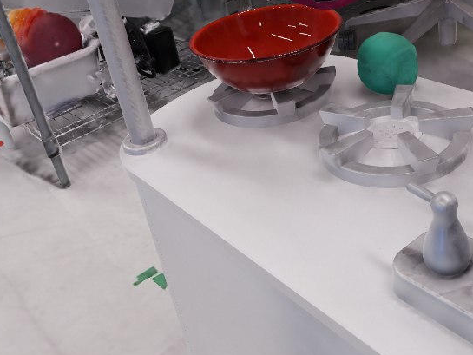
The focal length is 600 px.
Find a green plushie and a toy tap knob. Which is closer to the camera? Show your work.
Green plushie: pixel (391, 63), depth ≈ 58.9 cm
Toy tap knob: pixel (445, 241), depth ≈ 35.0 cm
Depths: 35.0 < 58.9
Closer to the camera: toy tap knob
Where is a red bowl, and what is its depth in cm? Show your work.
Position in the image: (295, 55)
Edge pixels: (201, 60), (334, 38)
Apparent size = √((334 − 201)² + (60 − 38)²) = 135 px
Actual size ≈ 13.1 cm
Depth = focal length × actual size ÷ apparent size = 600 × 13.1 ÷ 135 = 58.2 cm
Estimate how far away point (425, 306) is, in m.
0.357
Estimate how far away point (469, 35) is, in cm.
186.0
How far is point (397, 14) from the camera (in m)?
1.761
